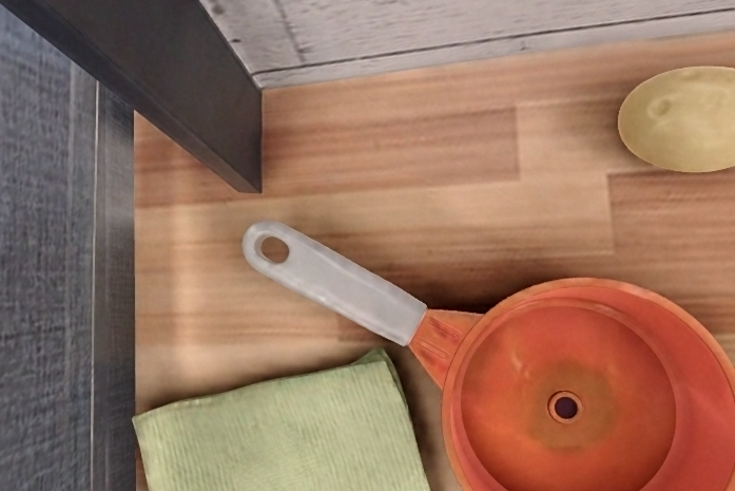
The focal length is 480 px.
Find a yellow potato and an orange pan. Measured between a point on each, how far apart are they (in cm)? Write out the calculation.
Yellow potato: at (653, 126), depth ≈ 15.2 cm
Orange pan: at (611, 401), depth ≈ 16.8 cm
Difference in the image plane ≈ 9.1 cm
Depth difference = 16.8 − 15.2 = 1.6 cm
Total distance = √(difference in the image plane² + depth difference²) = √(9.1² + 1.6²) = 9.2 cm
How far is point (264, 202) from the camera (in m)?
0.200
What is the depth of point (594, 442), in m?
0.168
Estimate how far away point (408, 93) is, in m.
0.192
